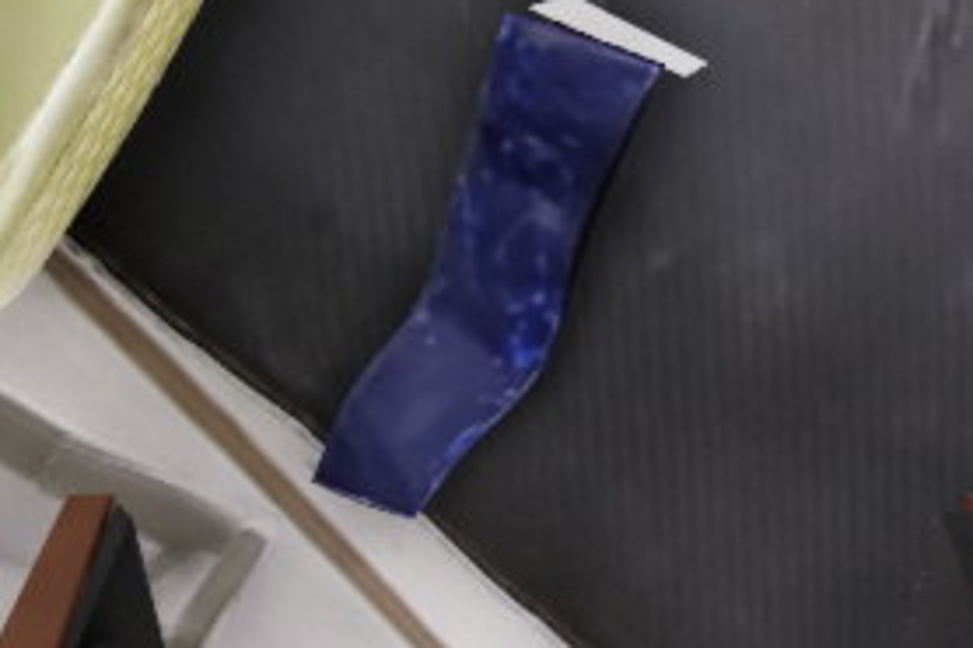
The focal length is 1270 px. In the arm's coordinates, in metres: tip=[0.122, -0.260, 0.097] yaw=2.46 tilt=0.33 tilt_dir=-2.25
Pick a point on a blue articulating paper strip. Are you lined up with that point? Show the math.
Blue articulating paper strip: pixel (488, 324)
Spot straight below the gripper: (527, 352)
Offset right in the picture ≈ -0.006 m
Offset up in the picture ≈ 0.004 m
Picture right, in the arm's axes = (cos(yaw), sin(yaw)) = (cos(2.46), sin(2.46)) = (-0.777, 0.630)
Picture up, in the arm's axes = (-sin(yaw), cos(yaw)) = (-0.630, -0.777)
Move = offset right · picture right + offset up · picture up = -0.006 · (-0.777, 0.630) + 0.004 · (-0.630, -0.777) = (0.002, -0.007) m
New position = tip + move = (0.122, -0.260) + (0.002, -0.007) = (0.124, -0.267) m
Length of the move = √(0.002² + (-0.007)²) = 0.007 m
Lined up (within 0.02 m)? 0.007 < 0.02, so yes
